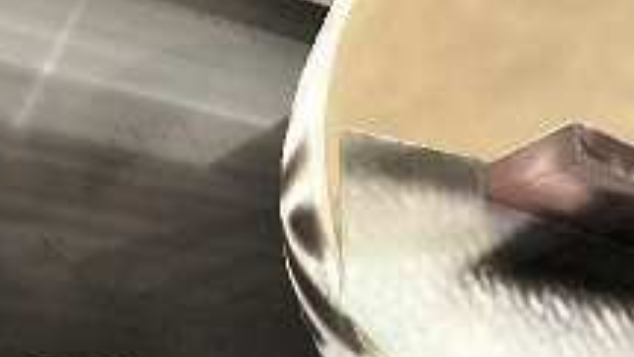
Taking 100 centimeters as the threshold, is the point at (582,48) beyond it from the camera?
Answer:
No
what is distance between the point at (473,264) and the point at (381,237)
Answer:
It comes to 4.3 centimeters.
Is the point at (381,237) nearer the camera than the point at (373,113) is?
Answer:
Yes
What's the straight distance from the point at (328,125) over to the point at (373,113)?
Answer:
Just about 4.6 centimeters.
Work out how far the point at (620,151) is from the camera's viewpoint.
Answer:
Close to 25.8 centimeters.
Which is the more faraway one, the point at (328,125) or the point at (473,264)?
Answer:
I think the point at (328,125).
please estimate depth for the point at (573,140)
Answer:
The point at (573,140) sits about 24.7 centimeters away.
